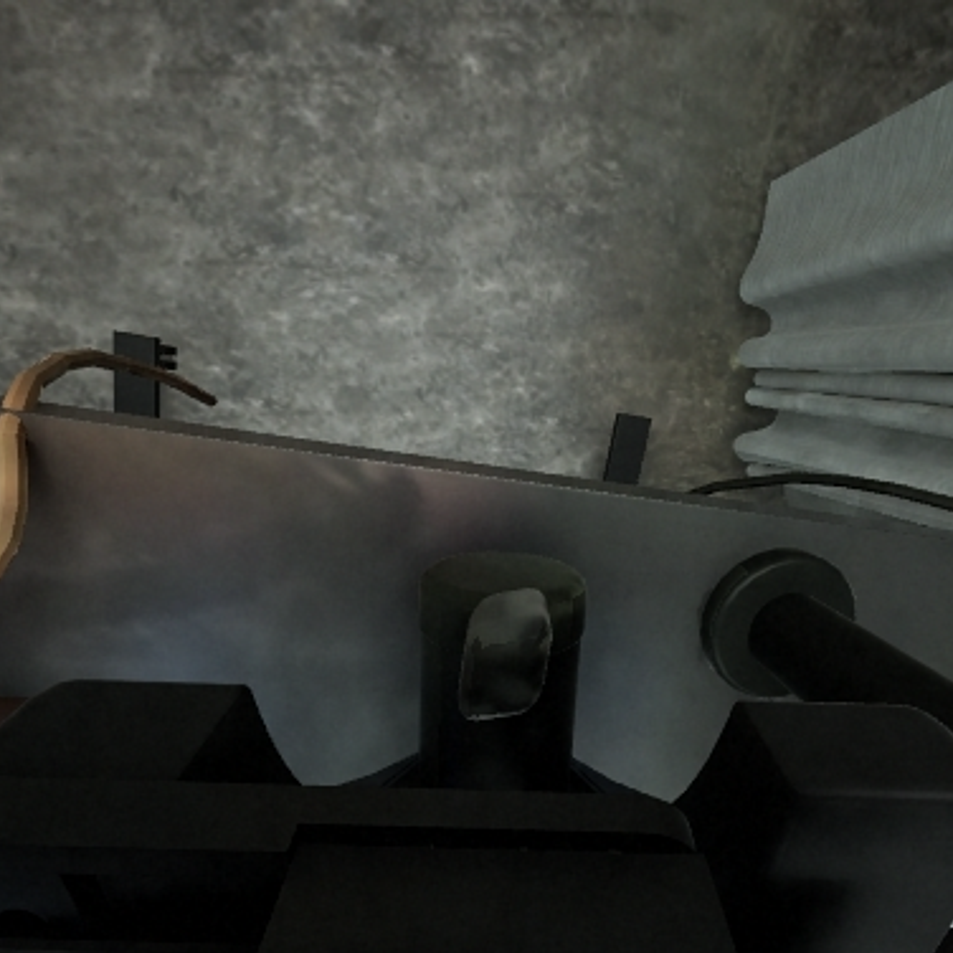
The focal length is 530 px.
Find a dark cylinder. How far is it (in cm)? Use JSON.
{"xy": [472, 670], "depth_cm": 9.3}
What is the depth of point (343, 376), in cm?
105.9
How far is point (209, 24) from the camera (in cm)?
89.3
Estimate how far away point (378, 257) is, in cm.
101.0
